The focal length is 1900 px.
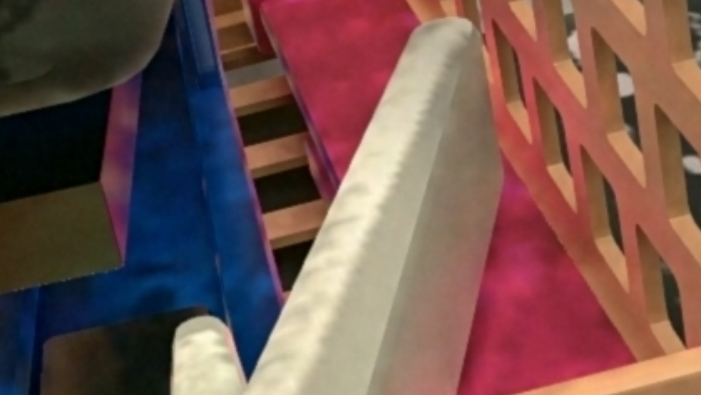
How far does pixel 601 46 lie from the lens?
0.677 ft

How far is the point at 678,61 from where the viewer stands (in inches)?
6.95

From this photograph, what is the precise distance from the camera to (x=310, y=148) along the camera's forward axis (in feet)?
0.940

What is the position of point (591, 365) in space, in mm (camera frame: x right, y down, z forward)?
(27, 19, 212)

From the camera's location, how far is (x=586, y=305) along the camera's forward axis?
22.3 centimetres

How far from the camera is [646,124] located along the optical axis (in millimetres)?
192

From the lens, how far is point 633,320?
222mm

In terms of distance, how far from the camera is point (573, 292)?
0.226 m

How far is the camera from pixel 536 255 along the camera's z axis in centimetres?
23.5

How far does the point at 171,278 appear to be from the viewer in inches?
9.84
